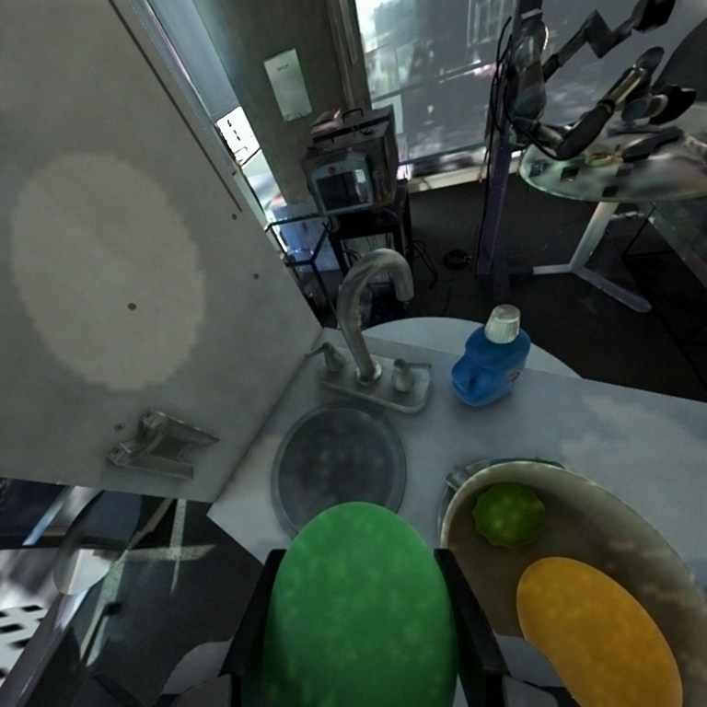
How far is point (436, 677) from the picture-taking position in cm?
6.2

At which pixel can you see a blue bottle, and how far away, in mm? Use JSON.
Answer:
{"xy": [472, 380], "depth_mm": 250}

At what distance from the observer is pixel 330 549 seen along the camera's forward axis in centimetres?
7.6

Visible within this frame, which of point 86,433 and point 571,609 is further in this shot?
point 86,433

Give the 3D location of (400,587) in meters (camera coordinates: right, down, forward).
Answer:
(0.013, 0.066, 0.069)

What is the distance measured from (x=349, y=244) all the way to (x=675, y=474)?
5.722ft

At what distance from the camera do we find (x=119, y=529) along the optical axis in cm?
119.3

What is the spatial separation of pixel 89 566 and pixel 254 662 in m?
1.83

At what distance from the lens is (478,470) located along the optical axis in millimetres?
237

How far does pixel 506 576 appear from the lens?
0.18m

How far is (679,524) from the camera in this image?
0.19 meters

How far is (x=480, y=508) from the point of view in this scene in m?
0.19

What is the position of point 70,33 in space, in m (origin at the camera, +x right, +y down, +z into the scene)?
(-0.166, -0.187, 0.144)

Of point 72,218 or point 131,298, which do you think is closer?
point 72,218

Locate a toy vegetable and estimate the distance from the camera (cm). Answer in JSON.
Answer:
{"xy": [506, 524], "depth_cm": 17.3}

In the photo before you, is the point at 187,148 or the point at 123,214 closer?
the point at 123,214

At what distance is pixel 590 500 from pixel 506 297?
1844 millimetres

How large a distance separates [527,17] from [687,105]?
672 mm

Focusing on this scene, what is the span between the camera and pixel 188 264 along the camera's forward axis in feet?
0.73
